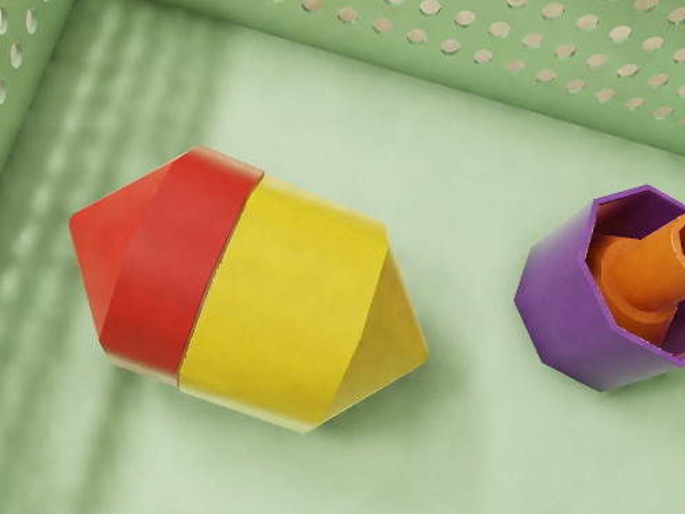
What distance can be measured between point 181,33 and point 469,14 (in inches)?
5.35

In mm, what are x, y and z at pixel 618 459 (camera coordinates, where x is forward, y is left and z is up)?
(225, -102, -75)

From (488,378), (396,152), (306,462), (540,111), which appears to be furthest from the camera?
(540,111)

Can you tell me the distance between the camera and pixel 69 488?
0.596ft

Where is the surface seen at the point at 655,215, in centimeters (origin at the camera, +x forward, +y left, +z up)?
(22.7, -11.7, 1.5)

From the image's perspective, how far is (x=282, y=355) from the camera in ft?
0.508

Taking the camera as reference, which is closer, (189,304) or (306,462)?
(189,304)

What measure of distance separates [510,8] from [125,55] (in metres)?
0.146

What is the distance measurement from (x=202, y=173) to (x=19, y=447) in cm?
9.7

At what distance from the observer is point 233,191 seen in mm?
159

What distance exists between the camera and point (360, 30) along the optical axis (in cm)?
25.2

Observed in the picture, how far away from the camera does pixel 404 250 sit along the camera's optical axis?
0.237 m

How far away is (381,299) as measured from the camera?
0.161 metres

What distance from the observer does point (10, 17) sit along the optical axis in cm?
19.7

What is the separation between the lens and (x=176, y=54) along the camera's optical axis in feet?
0.805

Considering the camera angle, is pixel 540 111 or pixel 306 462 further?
pixel 540 111

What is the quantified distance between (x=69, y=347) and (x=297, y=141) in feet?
0.359

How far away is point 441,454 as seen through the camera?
0.690ft

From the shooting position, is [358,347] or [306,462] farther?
[306,462]

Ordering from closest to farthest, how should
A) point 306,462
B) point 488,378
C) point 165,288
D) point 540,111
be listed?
point 165,288 < point 306,462 < point 488,378 < point 540,111

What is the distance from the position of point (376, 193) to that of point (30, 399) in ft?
0.445

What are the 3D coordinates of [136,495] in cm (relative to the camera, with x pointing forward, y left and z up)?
(18.5, 6.0, -6.9)

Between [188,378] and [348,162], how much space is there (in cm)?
11.6
